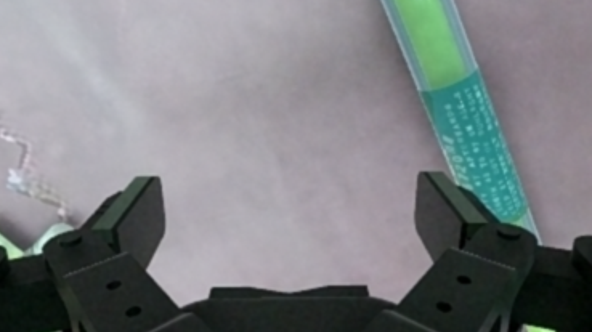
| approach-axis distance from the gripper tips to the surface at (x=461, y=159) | 6 cm |
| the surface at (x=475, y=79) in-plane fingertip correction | 8 cm right; 3 cm up |
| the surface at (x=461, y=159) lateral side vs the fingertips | right |
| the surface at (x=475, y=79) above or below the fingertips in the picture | above |
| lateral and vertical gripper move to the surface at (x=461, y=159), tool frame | 8 cm right; 1 cm down |
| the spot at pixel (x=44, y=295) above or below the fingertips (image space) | below |
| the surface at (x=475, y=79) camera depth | 20 cm |
